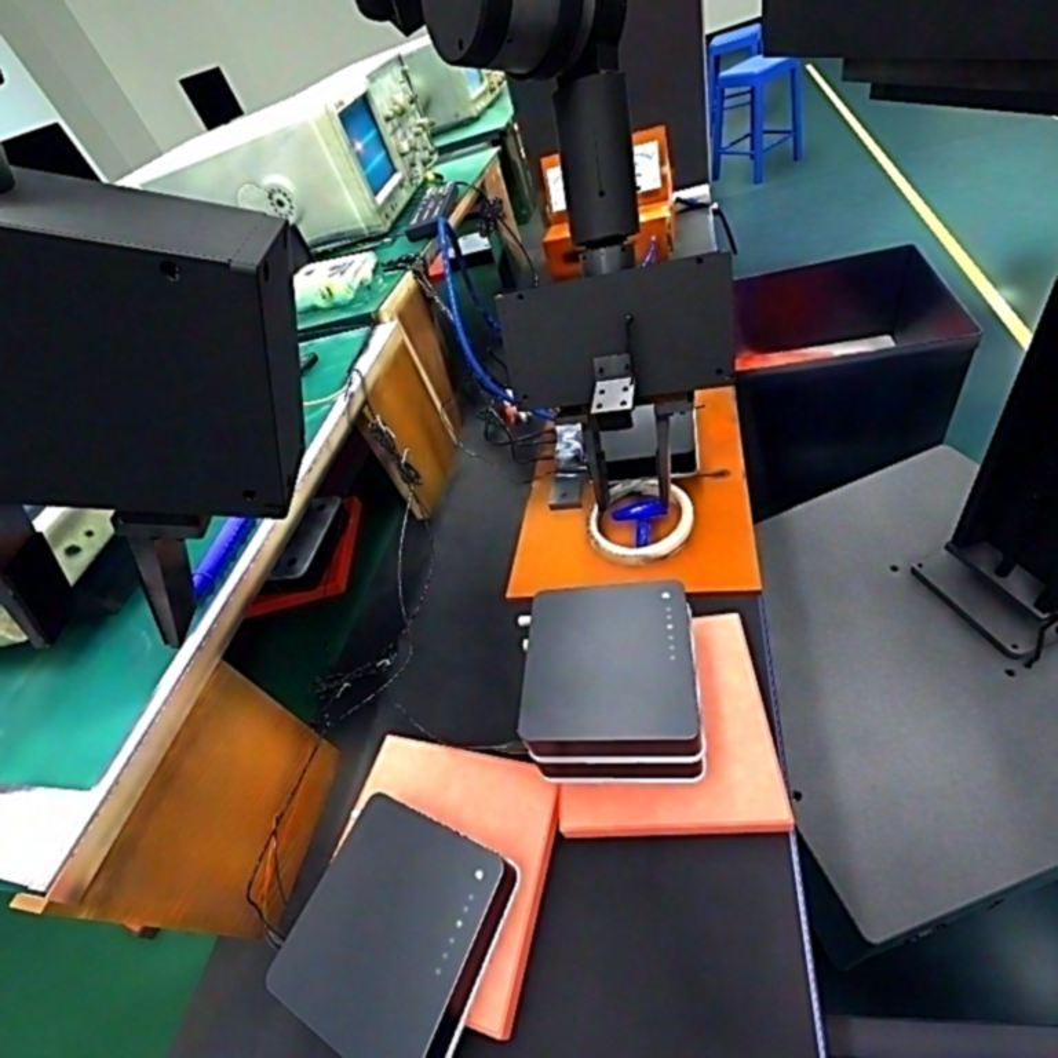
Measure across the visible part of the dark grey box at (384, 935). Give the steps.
Real size ≈ 11.0 cm
Opposite edges: (310, 896), (479, 986)
Size in pixels = √((479 - 310)² + (986 - 896)²) = 191 px
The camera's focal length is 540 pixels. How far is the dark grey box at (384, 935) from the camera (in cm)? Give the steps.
Depth = focal length × real size / size in pixels = 540 × 11.0 / 191 = 31.1 cm
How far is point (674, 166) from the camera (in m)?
1.03
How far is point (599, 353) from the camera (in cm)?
37.4
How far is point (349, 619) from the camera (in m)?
0.53
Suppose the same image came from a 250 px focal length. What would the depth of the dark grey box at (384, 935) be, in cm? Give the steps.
Depth = focal length × real size / size in pixels = 250 × 11.0 / 191 = 14.4 cm
